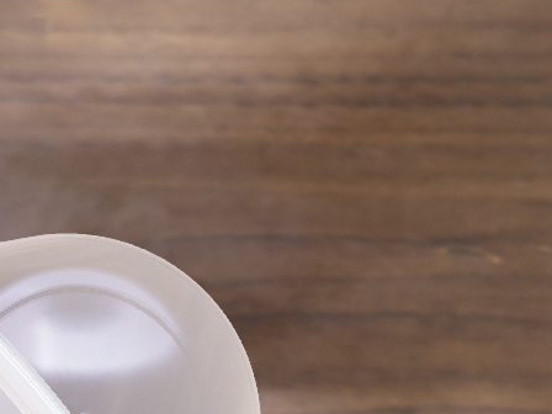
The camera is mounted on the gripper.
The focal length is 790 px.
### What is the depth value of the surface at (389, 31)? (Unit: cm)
16.1 cm

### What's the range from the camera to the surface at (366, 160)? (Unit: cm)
16.2 cm

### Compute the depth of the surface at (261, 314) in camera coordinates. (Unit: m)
0.164 m

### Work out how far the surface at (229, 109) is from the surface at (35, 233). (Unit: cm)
4.8 cm

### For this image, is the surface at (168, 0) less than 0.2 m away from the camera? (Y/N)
Y

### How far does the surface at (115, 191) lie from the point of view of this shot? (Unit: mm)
161 mm

